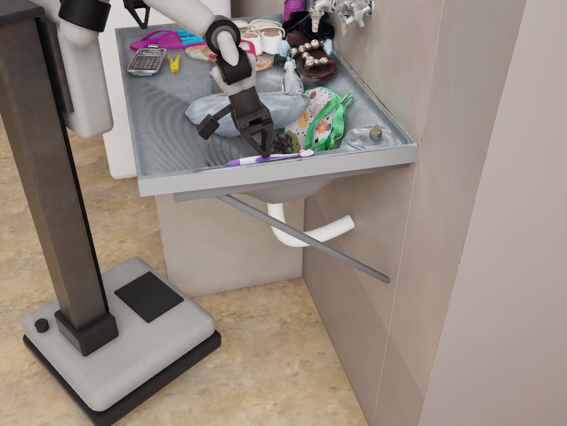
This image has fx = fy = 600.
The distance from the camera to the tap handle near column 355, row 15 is 1.29 metres.
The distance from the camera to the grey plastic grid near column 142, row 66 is 1.57 metres.
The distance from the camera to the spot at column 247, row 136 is 1.16 metres.
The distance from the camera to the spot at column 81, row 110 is 1.44 metres.
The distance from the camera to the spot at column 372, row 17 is 1.37 metres.
